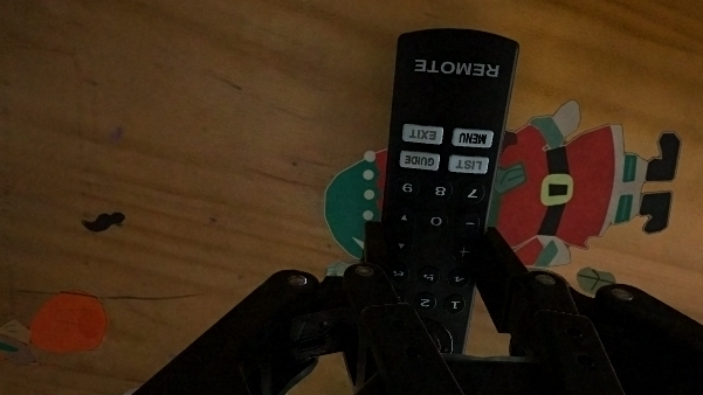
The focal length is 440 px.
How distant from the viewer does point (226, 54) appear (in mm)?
186

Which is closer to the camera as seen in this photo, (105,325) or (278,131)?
(278,131)

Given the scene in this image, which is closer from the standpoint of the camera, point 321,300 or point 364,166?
point 321,300

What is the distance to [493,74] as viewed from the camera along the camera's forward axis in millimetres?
138

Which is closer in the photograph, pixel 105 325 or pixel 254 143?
pixel 254 143

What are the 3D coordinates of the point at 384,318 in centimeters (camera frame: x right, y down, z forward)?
(0.7, 2.6, 9.5)

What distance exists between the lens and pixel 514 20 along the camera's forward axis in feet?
0.59

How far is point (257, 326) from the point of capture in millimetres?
98

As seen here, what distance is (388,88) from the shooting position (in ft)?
0.62

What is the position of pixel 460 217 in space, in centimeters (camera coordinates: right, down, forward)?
(3.8, 0.7, 15.3)

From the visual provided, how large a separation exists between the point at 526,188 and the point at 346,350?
124 millimetres

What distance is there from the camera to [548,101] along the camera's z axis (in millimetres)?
191

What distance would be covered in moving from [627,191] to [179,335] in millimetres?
232

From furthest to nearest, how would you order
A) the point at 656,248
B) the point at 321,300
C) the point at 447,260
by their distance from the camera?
the point at 656,248, the point at 447,260, the point at 321,300

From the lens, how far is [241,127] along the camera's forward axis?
196mm

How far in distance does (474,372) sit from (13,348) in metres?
0.26

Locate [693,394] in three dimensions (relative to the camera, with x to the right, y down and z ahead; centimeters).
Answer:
(7.8, 4.5, 10.0)

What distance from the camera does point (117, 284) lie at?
0.731 feet

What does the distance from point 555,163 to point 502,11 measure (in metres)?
0.07

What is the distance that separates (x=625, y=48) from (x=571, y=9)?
29mm

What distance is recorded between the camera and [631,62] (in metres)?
0.18

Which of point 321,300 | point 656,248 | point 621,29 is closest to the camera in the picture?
point 321,300

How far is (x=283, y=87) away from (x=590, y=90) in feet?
0.43
